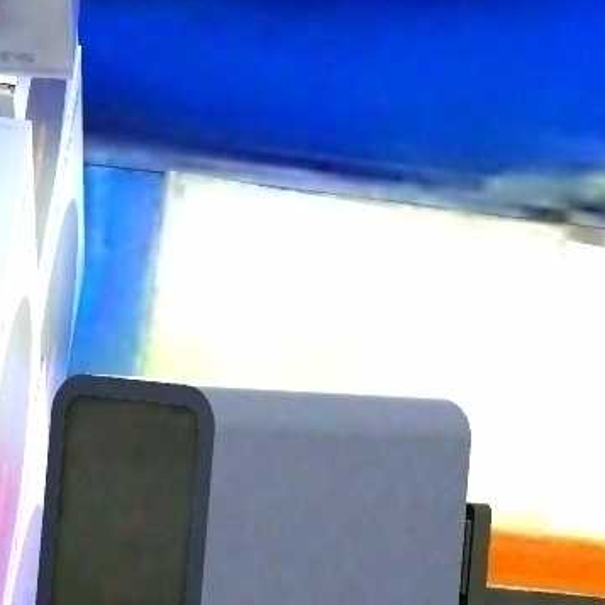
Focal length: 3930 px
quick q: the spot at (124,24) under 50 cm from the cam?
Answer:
no
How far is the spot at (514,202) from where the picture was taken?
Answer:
119.0 cm
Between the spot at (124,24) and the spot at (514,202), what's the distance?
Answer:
13.4 cm
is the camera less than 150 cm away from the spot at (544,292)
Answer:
yes
